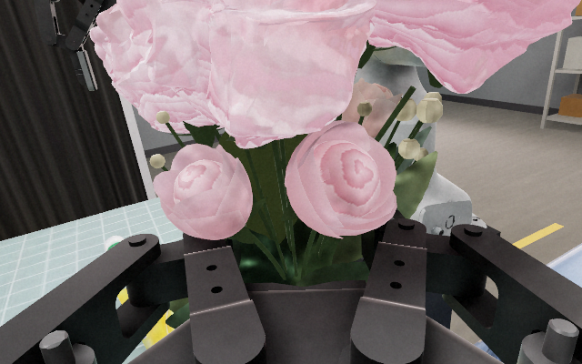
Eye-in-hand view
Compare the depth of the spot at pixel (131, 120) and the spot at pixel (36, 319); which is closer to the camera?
spot at pixel (36, 319)
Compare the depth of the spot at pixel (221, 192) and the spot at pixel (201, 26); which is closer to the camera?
spot at pixel (201, 26)
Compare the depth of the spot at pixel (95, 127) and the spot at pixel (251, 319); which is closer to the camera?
spot at pixel (251, 319)
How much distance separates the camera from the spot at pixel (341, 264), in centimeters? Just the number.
14.2
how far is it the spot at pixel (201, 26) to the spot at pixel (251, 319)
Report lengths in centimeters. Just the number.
5.6
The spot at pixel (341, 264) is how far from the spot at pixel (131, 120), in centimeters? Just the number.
159.1
